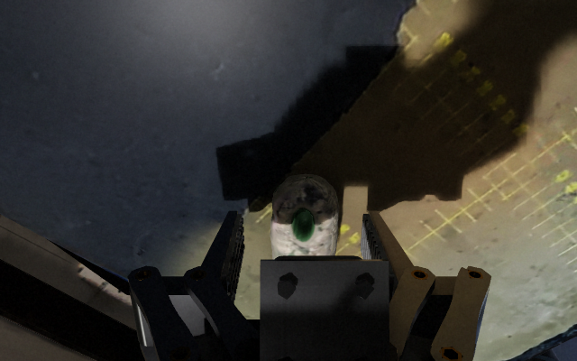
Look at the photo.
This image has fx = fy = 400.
Operator: Between the spot at <218, 242> and the putty knife near <290, 235>, which is nearer the lens? Answer in a sentence.
Robot: The spot at <218, 242> is closer.
Operator: Given the spot at <342, 268> and the spot at <81, 318>, return the one closer to the camera. Answer in a sentence.
Robot: That's the spot at <342, 268>.
Operator: Say the depth of the spot at <91, 318>. Give it in centimeters. Answer in a sentence.
Robot: It's roughly 27.8 cm from the lens.
Operator: What is the depth value of the spot at <286, 256> (centimeters)? Answer in a sentence.
Robot: It's 9.9 cm away.
Operator: The spot at <363, 290>: more than 6 cm from the lens or not?
Robot: yes
Operator: What's the camera depth reading for the spot at <198, 292> (centimeters)? Tell me briefly.
Robot: Roughly 13.5 cm from the viewpoint.
